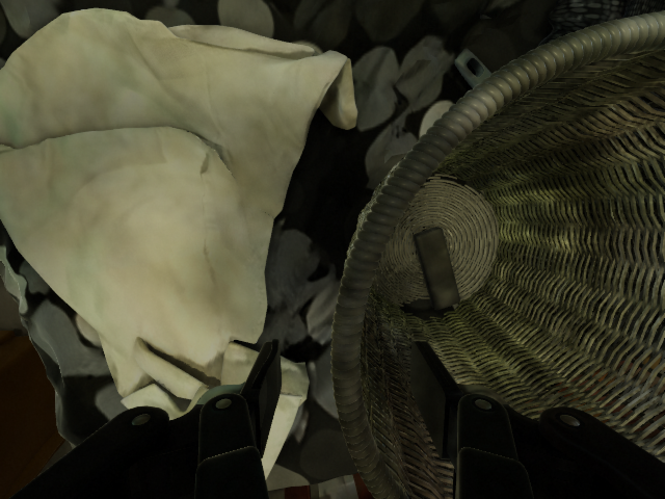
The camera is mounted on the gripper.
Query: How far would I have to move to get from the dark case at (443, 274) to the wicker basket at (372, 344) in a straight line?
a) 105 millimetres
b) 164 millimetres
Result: b)
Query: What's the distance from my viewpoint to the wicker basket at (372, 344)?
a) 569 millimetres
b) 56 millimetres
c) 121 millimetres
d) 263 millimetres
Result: d)
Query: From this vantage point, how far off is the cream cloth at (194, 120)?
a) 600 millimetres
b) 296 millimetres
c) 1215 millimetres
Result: b)
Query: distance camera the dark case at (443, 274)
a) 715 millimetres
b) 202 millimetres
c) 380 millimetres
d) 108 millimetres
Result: c)
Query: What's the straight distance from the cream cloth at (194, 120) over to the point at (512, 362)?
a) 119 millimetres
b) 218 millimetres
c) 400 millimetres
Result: c)
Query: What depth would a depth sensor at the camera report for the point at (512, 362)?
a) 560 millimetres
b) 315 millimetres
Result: b)
